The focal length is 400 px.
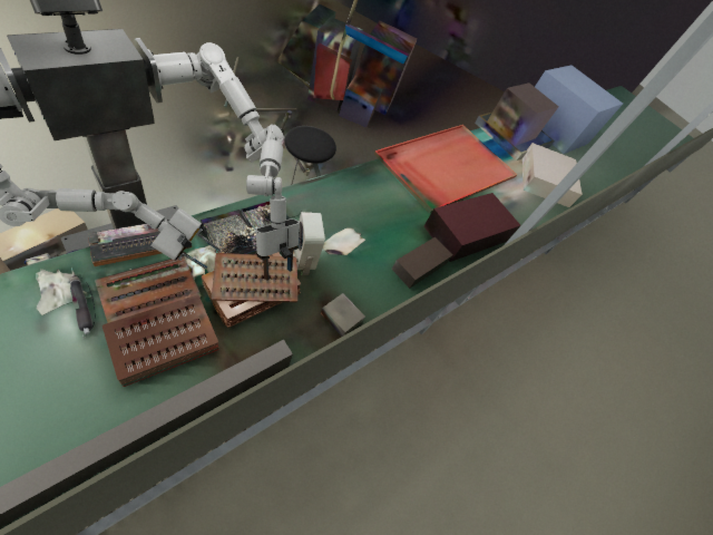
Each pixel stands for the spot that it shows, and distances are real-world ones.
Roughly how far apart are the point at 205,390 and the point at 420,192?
143.1 centimetres

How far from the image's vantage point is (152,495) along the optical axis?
1569 mm

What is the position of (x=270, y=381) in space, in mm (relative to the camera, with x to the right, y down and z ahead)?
(-224, 296, 1027)

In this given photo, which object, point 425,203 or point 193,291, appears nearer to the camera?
point 193,291

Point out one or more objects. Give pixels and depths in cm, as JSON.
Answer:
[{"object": "white rag", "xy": [57, 294], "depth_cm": 133.7}, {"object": "reddish-brown flat plate", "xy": [135, 284], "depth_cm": 142.0}, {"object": "red tray", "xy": [452, 174], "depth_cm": 226.0}]

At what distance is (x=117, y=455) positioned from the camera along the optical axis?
3.548 feet

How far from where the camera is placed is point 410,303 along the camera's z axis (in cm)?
129.7

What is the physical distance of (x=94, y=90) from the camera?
1.19 metres

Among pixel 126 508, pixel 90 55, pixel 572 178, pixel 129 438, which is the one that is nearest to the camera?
pixel 129 438

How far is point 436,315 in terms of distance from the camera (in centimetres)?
231.7

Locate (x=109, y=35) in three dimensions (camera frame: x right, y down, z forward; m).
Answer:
(-0.768, -0.723, 1.234)

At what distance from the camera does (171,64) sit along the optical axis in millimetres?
1323

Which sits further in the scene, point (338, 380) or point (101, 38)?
point (338, 380)

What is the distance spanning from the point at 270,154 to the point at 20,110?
71.6cm

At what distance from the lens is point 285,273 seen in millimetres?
1516

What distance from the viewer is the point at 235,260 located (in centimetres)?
149.5

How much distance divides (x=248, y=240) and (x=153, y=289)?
401 millimetres

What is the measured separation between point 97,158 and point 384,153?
1.37m
